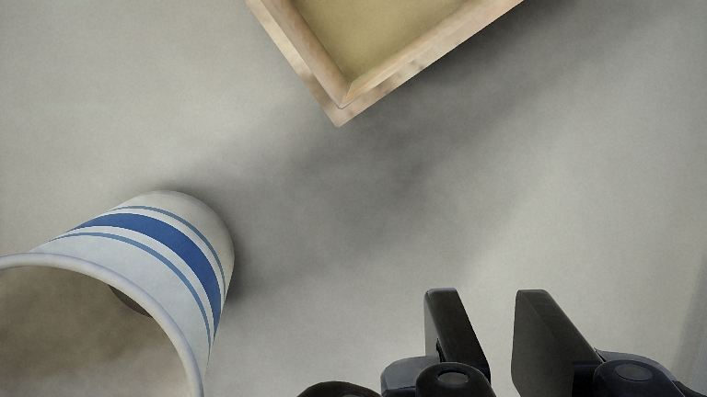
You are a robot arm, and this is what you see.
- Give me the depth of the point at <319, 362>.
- Estimated at 35.5 centimetres.
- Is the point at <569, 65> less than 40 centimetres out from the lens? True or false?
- True.
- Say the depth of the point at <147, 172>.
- Roughly 33.2 centimetres from the viewpoint.
